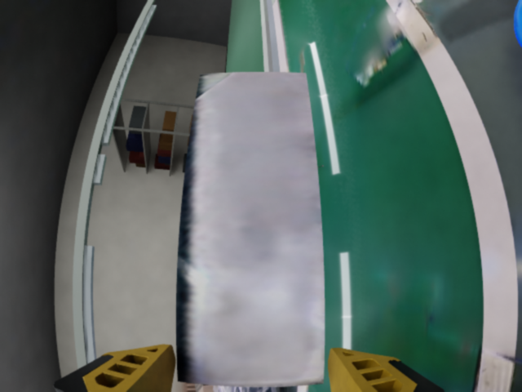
Where's the white conveyor rail seen at (493, 199) relative to you, gripper frame, all three ways? Answer: 229 millimetres right, then 72 millimetres up, then 72 millimetres forward
